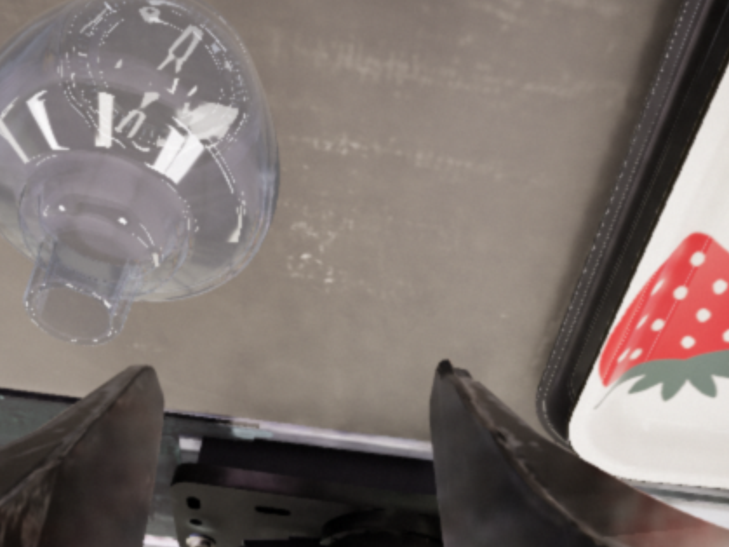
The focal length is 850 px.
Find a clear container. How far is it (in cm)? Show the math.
Pixel: (107, 93)
Endpoints: (57, 5), (190, 297)
Size in the image = √((190 − 57)² + (297 − 5)²) = 321 px
True size ≈ 7.2 cm
Depth = focal length × true size ÷ size in the image = 850 × 7.2 ÷ 321 = 19.1 cm
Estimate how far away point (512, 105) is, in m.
0.232
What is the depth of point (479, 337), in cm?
31.1
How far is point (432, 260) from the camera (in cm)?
28.2
